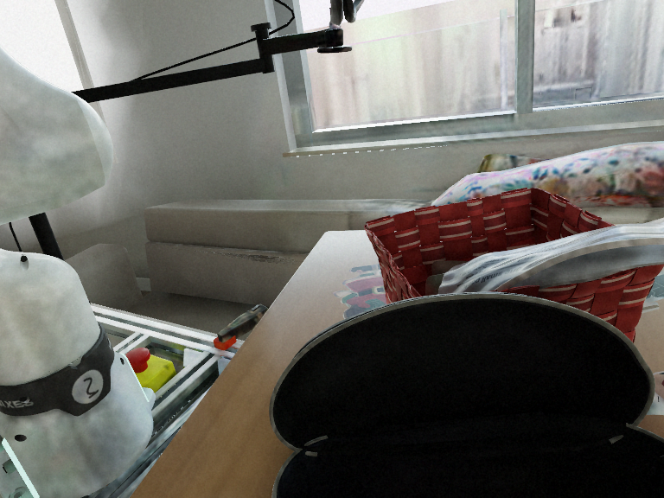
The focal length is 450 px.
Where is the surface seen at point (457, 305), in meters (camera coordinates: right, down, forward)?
(0.058, 0.027, 0.216)

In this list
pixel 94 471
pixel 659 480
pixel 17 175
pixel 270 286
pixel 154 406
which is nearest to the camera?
pixel 659 480

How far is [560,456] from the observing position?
0.209 m

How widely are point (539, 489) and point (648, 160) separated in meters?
1.265

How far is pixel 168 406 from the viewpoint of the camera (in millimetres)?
590

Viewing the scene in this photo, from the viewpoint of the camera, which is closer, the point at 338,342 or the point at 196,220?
the point at 338,342

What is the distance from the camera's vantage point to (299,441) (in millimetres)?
225

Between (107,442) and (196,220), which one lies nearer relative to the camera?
(107,442)

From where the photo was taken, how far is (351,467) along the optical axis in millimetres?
225

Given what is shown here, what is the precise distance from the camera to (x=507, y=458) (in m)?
0.213

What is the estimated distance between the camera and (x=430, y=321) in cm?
22.3

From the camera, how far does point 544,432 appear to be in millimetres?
210

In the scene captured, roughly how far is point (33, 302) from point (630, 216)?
1288 millimetres

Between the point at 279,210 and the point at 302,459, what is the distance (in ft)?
4.512

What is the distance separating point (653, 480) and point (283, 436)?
6.22 inches

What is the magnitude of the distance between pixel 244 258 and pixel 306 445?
1.435m

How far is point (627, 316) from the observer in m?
0.246

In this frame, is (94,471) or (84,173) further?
(94,471)

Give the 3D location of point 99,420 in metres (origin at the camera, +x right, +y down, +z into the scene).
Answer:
(-0.242, 0.179, 0.453)

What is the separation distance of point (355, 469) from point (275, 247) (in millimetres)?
1374

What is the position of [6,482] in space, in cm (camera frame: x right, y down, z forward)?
(-35.3, 25.3, 46.5)

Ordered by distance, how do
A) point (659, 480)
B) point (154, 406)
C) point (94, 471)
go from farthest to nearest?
1. point (154, 406)
2. point (94, 471)
3. point (659, 480)

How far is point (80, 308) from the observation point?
435 mm
